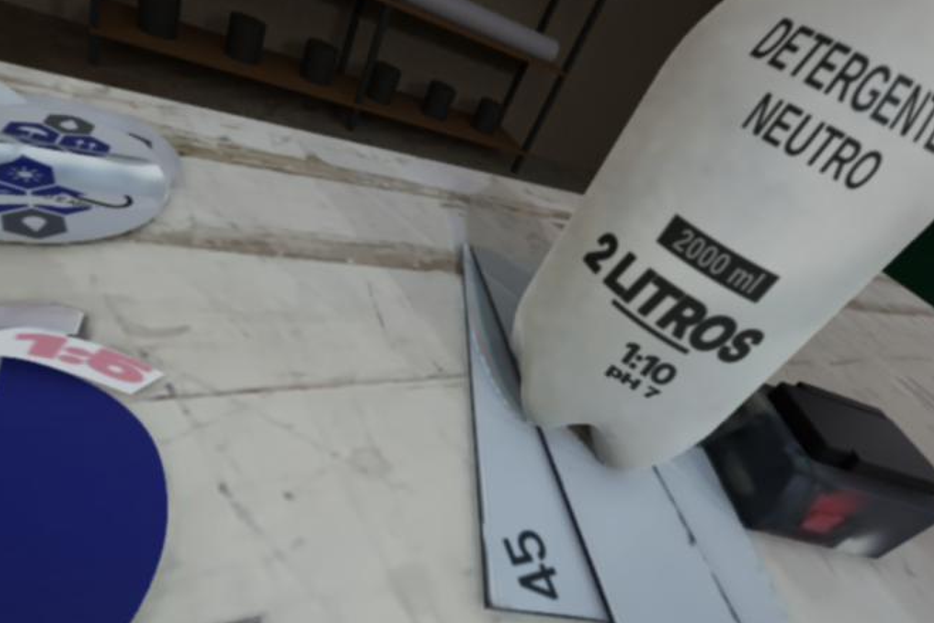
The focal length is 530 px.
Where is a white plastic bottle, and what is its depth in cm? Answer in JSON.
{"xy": [869, 51], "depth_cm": 15.5}
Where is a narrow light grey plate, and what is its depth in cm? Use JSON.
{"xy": [643, 535], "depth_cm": 24.5}
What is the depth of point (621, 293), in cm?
20.9
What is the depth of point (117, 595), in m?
0.149
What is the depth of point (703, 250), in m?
0.188
